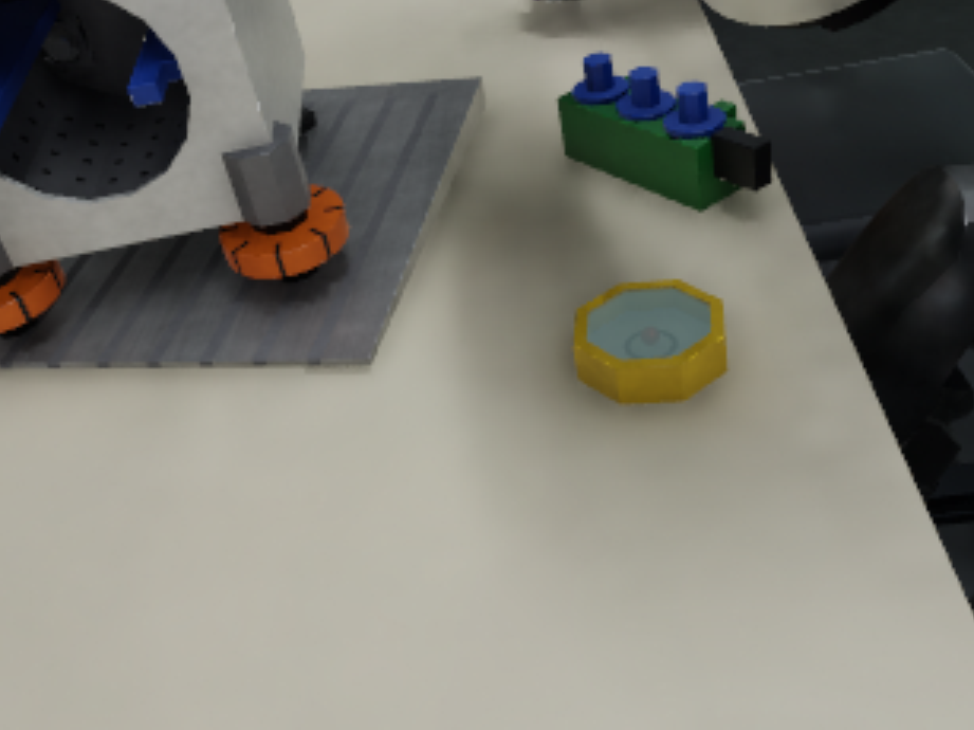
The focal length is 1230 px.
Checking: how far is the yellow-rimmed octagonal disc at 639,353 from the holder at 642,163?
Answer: 12.5 cm
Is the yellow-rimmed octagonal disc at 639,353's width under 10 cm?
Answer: Yes
